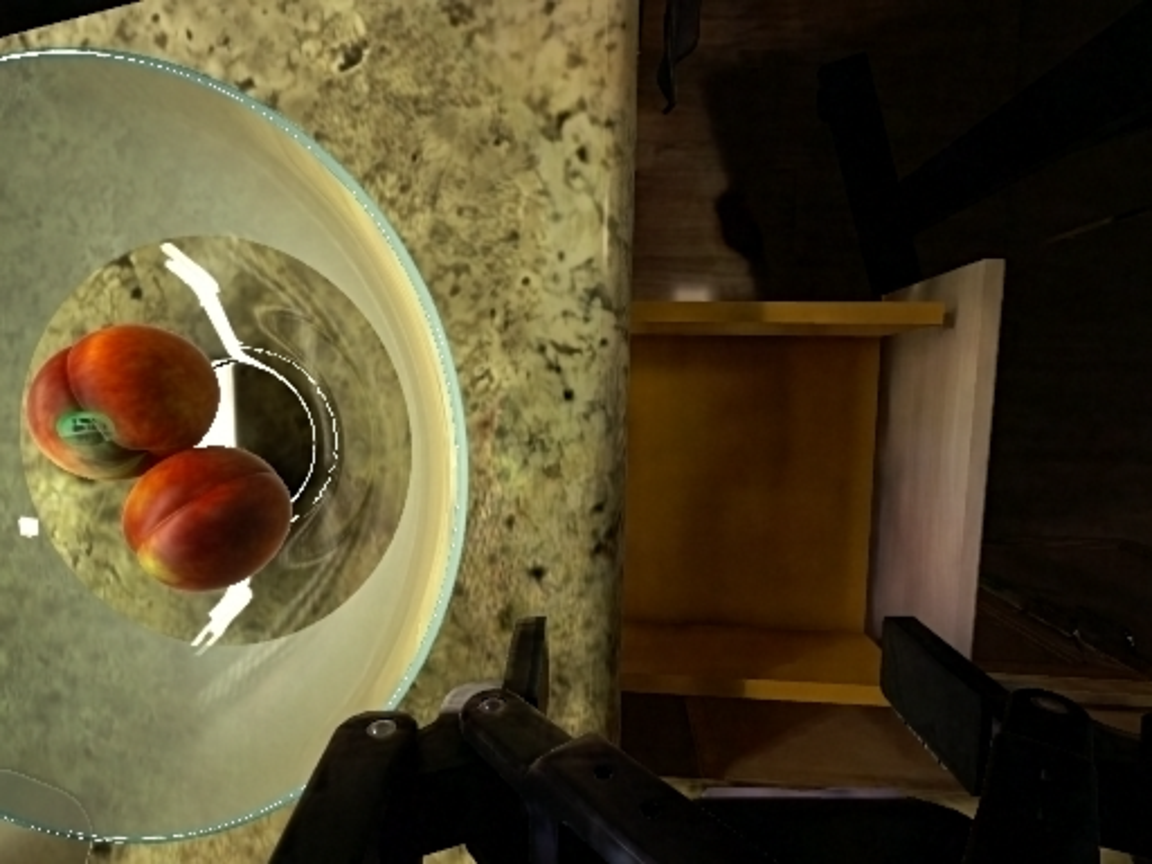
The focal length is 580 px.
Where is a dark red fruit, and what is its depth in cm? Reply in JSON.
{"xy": [196, 511], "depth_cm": 24.7}
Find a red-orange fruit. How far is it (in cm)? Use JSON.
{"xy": [154, 403], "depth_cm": 25.1}
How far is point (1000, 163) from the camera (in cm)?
69.1
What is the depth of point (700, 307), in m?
0.368
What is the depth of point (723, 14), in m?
1.133
